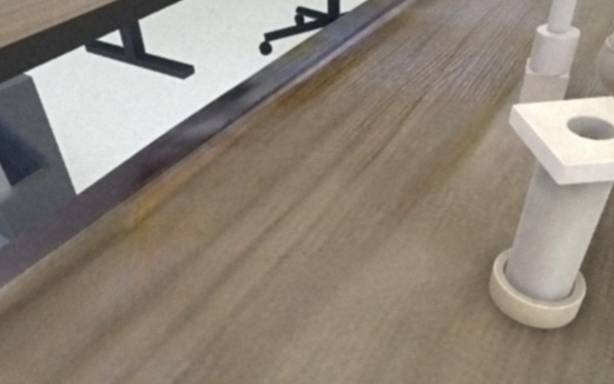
Operator: How far is pixel (487, 320) from me, looking through this camera (cm)? Leave out the unit.
Robot: 26.0
Operator: How far away from the viewer does the small cylinder at pixel (541, 60) sit (cm)? Leave out the unit.
Robot: 39.1
Operator: How far away from the viewer does the ring at pixel (516, 303) sit (cm)? Leave out the unit.
Robot: 25.4
Operator: Is pixel (436, 355) in excess of 40 centimetres from the lens?
Robot: no
Operator: What distance is pixel (323, 216) from the camera at (cm)? Leave out the unit.
Robot: 32.4
Operator: How much is the distance from the ring at pixel (516, 303) to the small cylinder at pixel (541, 60) (cm)? Leave out the unit.
Robot: 21.6
Operator: What's the z-distance of pixel (376, 298) from the camera (cm)? Leave out the unit.
Robot: 27.3
Operator: What is the depth value of pixel (134, 225) (cm)? Leave out the unit.
Robot: 32.2
